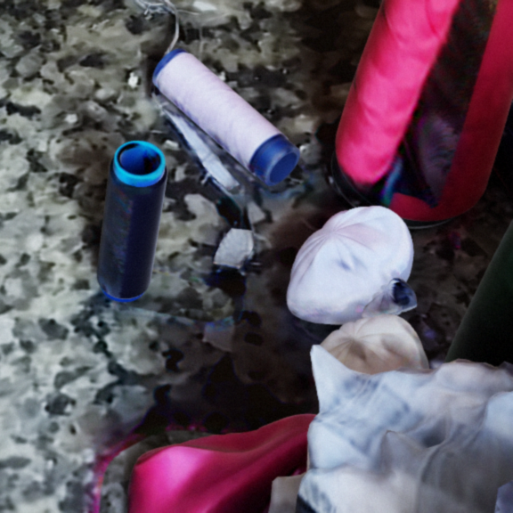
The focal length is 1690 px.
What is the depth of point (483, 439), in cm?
37.0
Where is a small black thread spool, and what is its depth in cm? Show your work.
Location: (135, 212)
Edge pixels: (103, 217), (159, 224)
Size in the image = sqrt((159 - 103)**2 + (224 - 217)**2) = 56 px
Physical size ~ 1.6 cm
Distance from the camera = focal length * physical size / size in the image = 1690 * 1.6 / 56 = 48.3 cm
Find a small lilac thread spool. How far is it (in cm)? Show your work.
Location: (229, 123)
Edge pixels: (161, 59), (289, 173)
Size in the image = sqrt((289 - 161)**2 + (173 - 59)**2) = 171 px
Physical size ~ 5.8 cm
Distance from the camera = focal length * physical size / size in the image = 1690 * 5.8 / 171 = 57.3 cm
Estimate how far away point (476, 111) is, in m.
0.510
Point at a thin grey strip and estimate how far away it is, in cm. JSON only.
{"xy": [212, 166], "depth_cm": 55.2}
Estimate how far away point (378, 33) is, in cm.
51.3
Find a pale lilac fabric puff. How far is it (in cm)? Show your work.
Location: (358, 258)
Edge pixels: (291, 269), (412, 261)
Size in the image = sqrt((412 - 291)**2 + (269 - 261)**2) = 121 px
Physical size ~ 3.6 cm
Distance from the camera = focal length * physical size / size in the image = 1690 * 3.6 / 121 = 50.3 cm
